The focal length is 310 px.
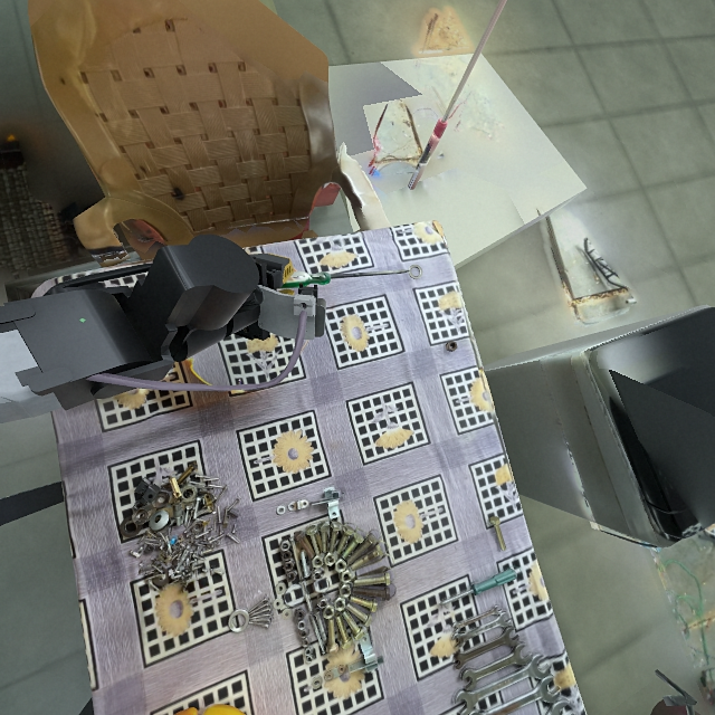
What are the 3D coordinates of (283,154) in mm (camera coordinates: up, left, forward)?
(400, 147, 608)

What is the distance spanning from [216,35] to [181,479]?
66.8cm

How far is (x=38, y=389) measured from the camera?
0.641ft

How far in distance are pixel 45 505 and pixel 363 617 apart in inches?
25.14

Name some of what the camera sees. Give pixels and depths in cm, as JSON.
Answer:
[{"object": "green screwdriver", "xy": [303, 275], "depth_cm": 43.5}, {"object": "teal screwdriver", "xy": [475, 589], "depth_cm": 52.9}]

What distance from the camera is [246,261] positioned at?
0.860 ft

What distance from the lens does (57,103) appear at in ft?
1.466

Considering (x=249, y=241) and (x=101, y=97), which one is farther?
(x=249, y=241)

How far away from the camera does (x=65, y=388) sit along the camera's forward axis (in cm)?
21.0

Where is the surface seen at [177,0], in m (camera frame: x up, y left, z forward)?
(0.496, 0.251, 0.429)

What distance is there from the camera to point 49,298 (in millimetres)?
218

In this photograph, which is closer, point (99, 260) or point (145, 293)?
point (145, 293)

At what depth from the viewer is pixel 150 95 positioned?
1.544ft

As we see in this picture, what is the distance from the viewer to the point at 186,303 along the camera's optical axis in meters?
0.231

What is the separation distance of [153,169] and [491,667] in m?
1.040

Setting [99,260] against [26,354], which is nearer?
[26,354]

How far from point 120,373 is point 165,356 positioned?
0.115 feet

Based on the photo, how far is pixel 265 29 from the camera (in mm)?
461
